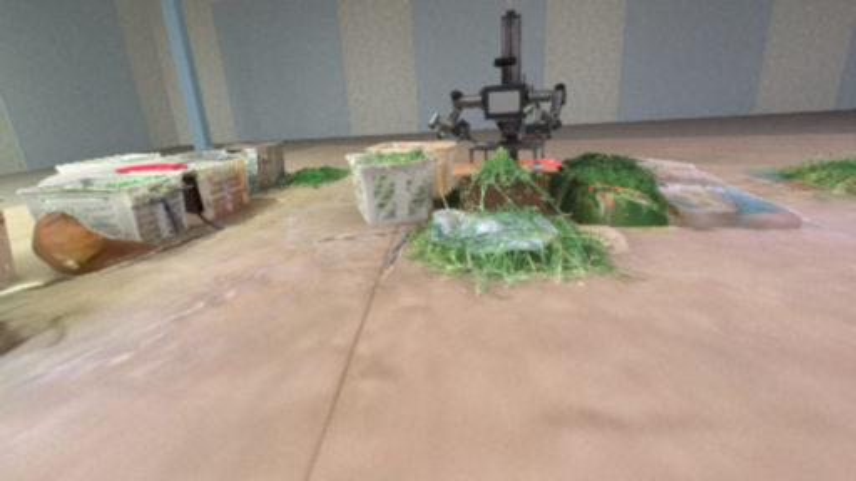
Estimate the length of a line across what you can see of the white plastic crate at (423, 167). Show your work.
Physical size: about 34.1 cm
Edge pixels: (393, 164), (398, 221)
Apparent size = sqrt((398 - 393)^2 + (221 - 164)^2) = 57 px
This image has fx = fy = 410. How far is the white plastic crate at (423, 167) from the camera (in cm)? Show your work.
Depth = focal length * physical size / apparent size = 410 * 34.1 / 57 = 245.3 cm
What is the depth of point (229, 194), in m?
2.957
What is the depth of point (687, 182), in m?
2.258
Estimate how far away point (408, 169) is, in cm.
237.2
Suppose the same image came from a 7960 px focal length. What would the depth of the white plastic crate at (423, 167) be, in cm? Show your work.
Depth = focal length * physical size / apparent size = 7960 * 34.1 / 57 = 4762.0 cm
